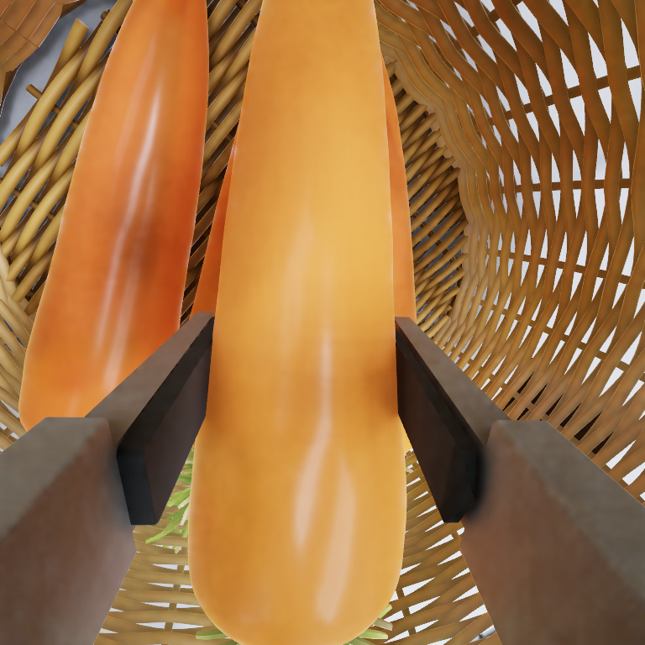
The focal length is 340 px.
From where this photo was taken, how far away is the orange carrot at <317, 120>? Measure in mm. about 57 millimetres
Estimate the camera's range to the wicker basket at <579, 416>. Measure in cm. about 12.1 centimetres
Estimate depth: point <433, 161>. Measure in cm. about 13.0 centimetres
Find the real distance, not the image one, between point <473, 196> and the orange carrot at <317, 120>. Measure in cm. about 9.7 centimetres
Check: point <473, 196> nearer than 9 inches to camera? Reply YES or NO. YES
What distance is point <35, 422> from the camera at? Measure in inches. about 4.1 inches
